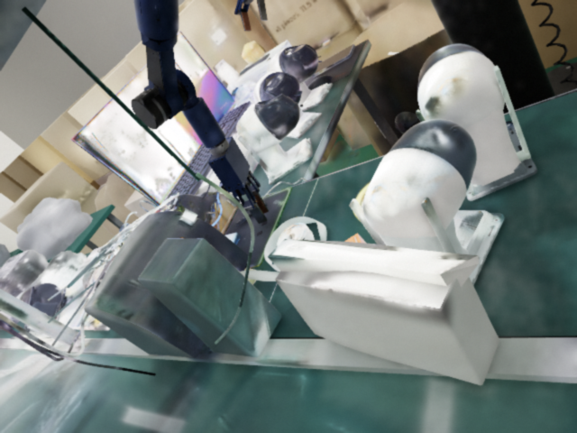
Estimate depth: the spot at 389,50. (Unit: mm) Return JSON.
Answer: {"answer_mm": 1863}
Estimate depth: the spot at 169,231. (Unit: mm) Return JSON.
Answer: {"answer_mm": 848}
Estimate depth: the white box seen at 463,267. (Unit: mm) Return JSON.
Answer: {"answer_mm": 404}
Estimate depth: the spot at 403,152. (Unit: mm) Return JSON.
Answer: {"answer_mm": 491}
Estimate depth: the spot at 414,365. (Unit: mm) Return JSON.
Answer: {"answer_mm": 500}
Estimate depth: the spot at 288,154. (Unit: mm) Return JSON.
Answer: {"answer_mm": 1126}
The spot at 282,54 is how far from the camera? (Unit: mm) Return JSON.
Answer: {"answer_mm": 1243}
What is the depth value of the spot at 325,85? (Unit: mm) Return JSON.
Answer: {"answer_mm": 1313}
